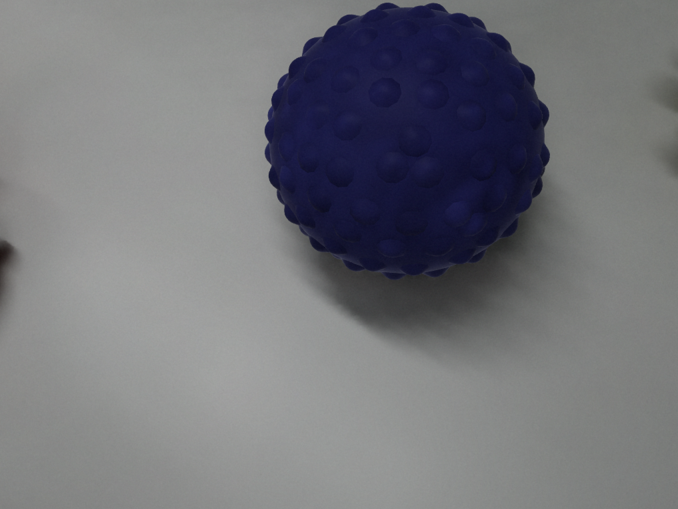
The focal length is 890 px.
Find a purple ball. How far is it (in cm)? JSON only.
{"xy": [387, 143], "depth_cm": 23.7}
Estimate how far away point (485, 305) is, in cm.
29.6
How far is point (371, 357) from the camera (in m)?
0.293
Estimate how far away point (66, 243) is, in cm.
32.3
